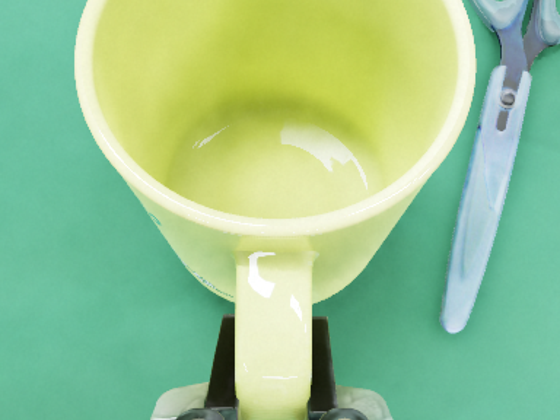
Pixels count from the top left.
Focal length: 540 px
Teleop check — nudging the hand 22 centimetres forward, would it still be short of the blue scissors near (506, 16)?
Nope
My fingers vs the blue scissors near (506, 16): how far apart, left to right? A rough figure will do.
Right by 10 centimetres
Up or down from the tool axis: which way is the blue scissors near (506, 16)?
Up
